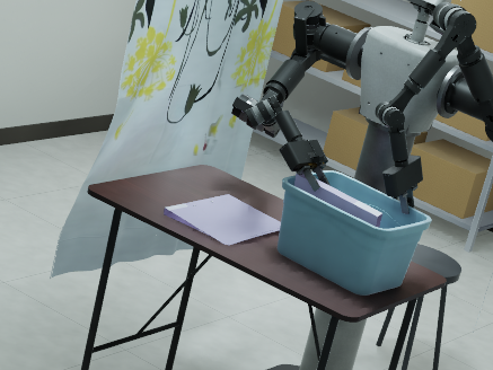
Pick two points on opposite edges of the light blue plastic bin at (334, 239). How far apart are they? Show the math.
Physical size ~ 41.3 cm
Opposite edges: (283, 201), (409, 262)
Apparent size = sqrt((409 - 283)**2 + (262 - 201)**2) = 140 px
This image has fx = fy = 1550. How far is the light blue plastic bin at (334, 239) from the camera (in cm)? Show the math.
Distance = focal length * physical size / apparent size = 1550 * 41.3 / 140 = 457.2 cm
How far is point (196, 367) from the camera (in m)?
5.496
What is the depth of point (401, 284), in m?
4.639
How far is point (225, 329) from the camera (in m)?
5.851
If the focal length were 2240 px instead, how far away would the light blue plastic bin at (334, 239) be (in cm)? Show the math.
Distance = focal length * physical size / apparent size = 2240 * 41.3 / 140 = 660.8 cm
